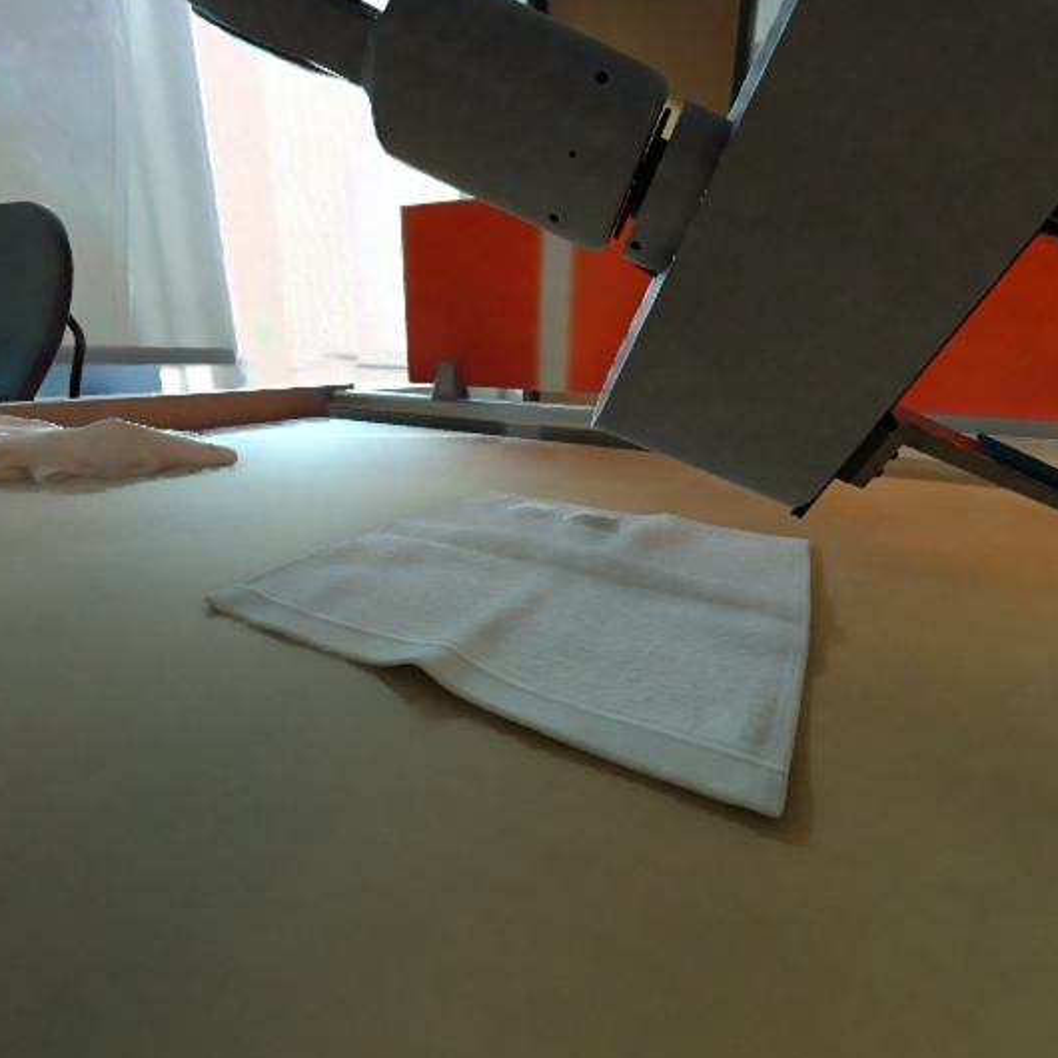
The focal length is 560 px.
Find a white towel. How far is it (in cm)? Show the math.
Location: (691, 623)
Endpoints: (248, 578), (803, 680)
Apparent span = sqrt((803 - 248)^2 + (680 - 578)^2) = 564 px
True span: about 30.5 cm
Distance from the camera = focal length * true span / apparent span = 560 * 30.5 / 564 = 30.3 cm
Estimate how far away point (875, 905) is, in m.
0.150
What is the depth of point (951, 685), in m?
0.254
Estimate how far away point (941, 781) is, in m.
0.196
